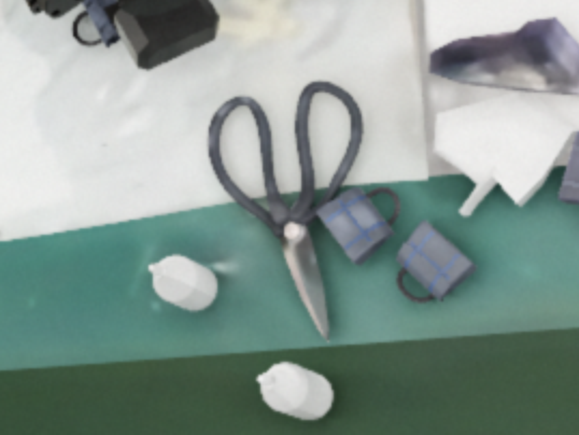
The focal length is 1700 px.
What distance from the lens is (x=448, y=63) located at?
3.800 feet

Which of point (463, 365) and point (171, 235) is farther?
point (171, 235)

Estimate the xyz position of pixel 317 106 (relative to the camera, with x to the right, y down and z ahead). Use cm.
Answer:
(1.9, -7.7, 118.9)

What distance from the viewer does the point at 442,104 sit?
1161mm

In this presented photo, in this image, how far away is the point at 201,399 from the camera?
3.842 ft

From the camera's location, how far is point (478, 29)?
3.820ft

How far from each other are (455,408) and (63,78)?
38.2 centimetres

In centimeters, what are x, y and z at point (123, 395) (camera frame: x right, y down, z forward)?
(-11.6, 12.5, 119.0)

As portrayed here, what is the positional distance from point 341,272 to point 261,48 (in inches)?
6.83

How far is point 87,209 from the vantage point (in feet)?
4.027

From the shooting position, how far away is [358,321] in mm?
1148

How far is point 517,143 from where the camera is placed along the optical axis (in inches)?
44.17

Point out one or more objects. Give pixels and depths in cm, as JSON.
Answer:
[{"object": "white bottle", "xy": [295, 395], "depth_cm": 108.1}, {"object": "crumpled white wad", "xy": [489, 128], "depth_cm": 113.3}, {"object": "black-handled scissors", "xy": [287, 218], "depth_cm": 116.7}]

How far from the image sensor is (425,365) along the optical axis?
44.41 inches

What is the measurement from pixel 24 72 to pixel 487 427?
17.18 inches

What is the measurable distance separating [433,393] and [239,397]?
134mm
